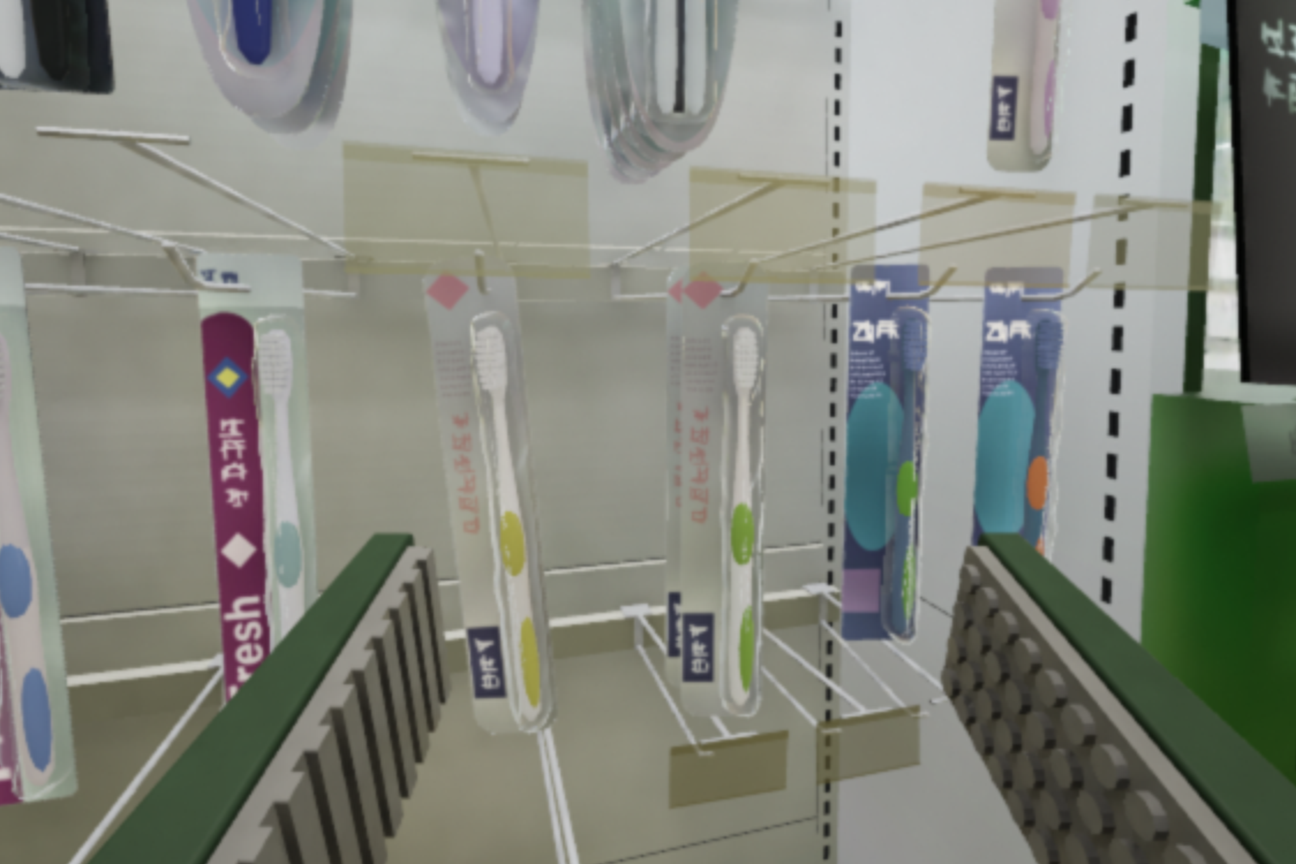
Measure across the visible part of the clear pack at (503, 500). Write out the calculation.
Real span ≈ 4.2 cm
Endpoints: (450, 507), (536, 497)
Apparent span = √((536 − 450)² + (507 − 497)²) = 87 px
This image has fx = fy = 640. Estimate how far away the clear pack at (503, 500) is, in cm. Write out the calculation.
Distance from the camera = focal length × real span ÷ apparent span = 640 × 4.2 ÷ 87 = 30.9 cm
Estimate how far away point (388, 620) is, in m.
0.06
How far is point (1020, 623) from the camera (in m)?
0.07
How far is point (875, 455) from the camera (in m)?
0.37
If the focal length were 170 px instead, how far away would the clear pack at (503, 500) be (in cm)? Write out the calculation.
Distance from the camera = focal length × real span ÷ apparent span = 170 × 4.2 ÷ 87 = 8.2 cm
